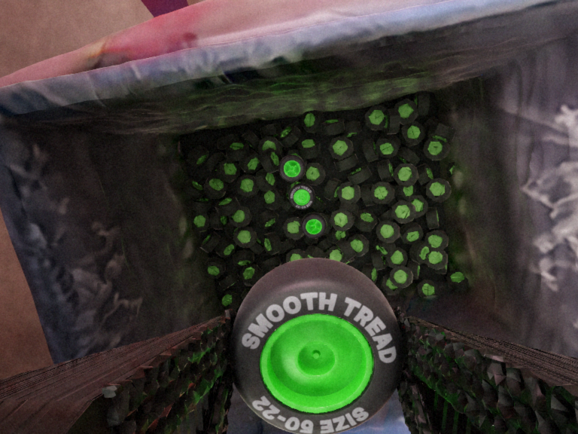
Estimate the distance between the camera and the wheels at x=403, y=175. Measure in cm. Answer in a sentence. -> Measured from the camera, the wheels at x=403, y=175 are 70.5 cm away.
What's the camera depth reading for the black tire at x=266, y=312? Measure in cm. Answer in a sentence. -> Judging by eye, the black tire at x=266, y=312 is 9.3 cm from the camera.
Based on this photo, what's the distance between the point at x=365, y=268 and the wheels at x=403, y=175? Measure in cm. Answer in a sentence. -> The distance separating the point at x=365, y=268 and the wheels at x=403, y=175 is roughly 22.0 cm.
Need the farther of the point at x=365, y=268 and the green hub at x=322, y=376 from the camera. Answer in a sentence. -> Seen from the camera, of the point at x=365, y=268 and the green hub at x=322, y=376 the further one is the point at x=365, y=268.
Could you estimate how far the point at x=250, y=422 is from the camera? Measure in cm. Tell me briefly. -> The point at x=250, y=422 is at a depth of 49.0 cm.
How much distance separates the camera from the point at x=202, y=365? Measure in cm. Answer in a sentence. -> The point at x=202, y=365 has a depth from the camera of 7.4 cm.
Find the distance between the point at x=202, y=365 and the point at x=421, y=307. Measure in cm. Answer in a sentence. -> The segment joining the point at x=202, y=365 and the point at x=421, y=307 has a length of 70.6 cm.
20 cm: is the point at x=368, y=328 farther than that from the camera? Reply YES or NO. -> NO
